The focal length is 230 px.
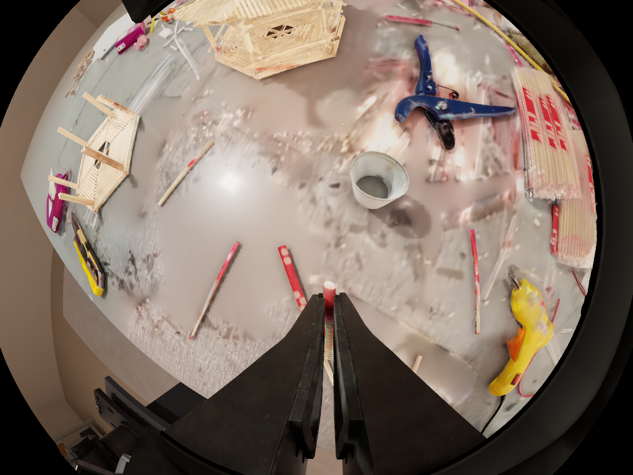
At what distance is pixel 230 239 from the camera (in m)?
0.222

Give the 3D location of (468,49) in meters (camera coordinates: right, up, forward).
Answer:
(0.238, 0.295, 0.219)

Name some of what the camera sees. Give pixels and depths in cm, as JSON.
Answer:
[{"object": "beige stick pavilion model", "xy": [265, 52], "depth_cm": 23.4}, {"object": "white cup", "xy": [370, 168], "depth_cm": 19.4}, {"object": "utility knife", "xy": [80, 239], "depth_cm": 23.7}, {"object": "yellow hot glue gun", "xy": [536, 320], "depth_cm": 16.2}]

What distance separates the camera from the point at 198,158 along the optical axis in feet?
0.761

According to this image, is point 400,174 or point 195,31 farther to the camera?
point 195,31

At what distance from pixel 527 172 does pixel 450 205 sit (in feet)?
0.431

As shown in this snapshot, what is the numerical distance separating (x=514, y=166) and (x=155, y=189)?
1.475ft

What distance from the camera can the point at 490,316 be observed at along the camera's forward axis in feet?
0.625

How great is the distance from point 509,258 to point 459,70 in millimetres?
256

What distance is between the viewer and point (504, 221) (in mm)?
198

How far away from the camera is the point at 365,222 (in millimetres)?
212

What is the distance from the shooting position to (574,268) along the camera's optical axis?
0.583 feet

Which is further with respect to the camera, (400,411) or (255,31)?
(255,31)

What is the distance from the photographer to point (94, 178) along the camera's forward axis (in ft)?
0.810

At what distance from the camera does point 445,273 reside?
201mm

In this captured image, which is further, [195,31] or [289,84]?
[195,31]

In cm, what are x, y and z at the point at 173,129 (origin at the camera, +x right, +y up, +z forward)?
(-19.2, 14.4, 24.4)

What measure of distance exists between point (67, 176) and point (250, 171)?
433 mm
